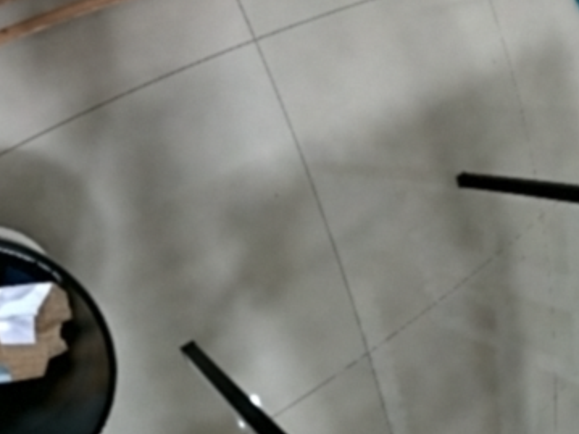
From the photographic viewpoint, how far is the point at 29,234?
0.65m

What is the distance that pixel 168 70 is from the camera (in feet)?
2.36

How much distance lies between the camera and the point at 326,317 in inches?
35.80

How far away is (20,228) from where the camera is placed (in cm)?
63.9

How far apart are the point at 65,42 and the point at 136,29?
0.10 meters

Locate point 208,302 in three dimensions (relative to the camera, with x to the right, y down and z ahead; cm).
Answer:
(-12.4, 13.3, 79.3)

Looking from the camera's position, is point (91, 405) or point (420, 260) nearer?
point (91, 405)

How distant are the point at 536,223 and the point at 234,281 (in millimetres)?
807

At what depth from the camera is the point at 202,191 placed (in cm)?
76.7

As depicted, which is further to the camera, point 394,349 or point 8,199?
point 394,349

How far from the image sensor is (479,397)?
1185mm

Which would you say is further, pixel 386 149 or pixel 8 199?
pixel 386 149

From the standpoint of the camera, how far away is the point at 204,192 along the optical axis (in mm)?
768

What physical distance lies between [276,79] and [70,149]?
0.34 meters

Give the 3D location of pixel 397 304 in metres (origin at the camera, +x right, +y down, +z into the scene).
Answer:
(0.213, 0.165, 0.992)

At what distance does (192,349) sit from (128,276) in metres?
0.15

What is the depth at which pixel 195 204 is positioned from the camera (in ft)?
2.51
